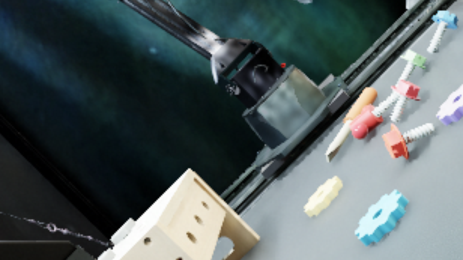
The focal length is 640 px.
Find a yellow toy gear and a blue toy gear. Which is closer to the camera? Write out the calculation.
Yellow toy gear: pixel (320, 202), depth ~ 69.9 cm
Blue toy gear: pixel (375, 230), depth ~ 51.4 cm
Compare the depths: 51.4 < 69.9
Answer: blue toy gear
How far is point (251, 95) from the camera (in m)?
1.048
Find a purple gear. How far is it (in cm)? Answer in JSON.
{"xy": [453, 104], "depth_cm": 60.2}
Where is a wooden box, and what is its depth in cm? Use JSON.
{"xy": [191, 230], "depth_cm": 68.6}
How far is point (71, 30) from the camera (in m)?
1.243
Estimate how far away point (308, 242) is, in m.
0.655
